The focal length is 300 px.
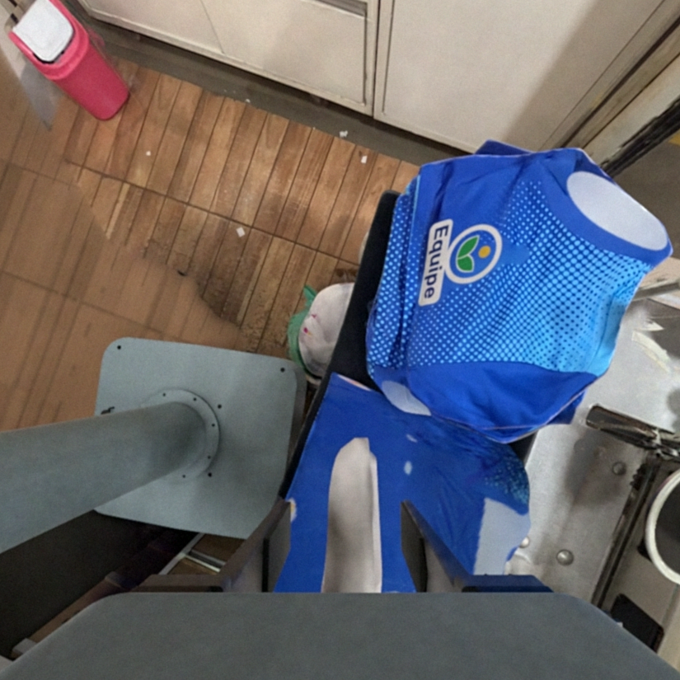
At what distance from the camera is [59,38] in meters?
1.040

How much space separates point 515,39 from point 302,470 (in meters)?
1.094

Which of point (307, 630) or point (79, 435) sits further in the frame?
point (79, 435)

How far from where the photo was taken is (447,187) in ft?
1.058

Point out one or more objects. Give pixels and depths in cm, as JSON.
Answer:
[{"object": "long white panel", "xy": [349, 566], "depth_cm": 14.8}, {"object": "pink bin", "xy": [35, 35], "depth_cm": 104.9}, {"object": "folded jersey", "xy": [380, 321], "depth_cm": 34.0}]

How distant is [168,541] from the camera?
0.768m

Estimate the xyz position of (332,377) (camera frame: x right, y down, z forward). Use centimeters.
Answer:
(-0.9, 5.3, 38.2)

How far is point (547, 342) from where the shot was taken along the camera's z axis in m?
0.291

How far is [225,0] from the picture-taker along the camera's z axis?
1030 millimetres

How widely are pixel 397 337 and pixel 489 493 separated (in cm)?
23.0

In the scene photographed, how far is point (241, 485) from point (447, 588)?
806 mm

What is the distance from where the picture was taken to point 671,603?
0.312 m

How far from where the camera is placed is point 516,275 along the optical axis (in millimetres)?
298

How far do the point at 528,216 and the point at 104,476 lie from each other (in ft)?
2.298

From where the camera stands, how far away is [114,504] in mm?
794

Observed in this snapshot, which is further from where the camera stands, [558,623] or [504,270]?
[504,270]

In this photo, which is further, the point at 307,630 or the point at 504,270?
the point at 504,270

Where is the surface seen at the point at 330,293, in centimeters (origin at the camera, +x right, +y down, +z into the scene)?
(-2.8, -12.8, 91.5)
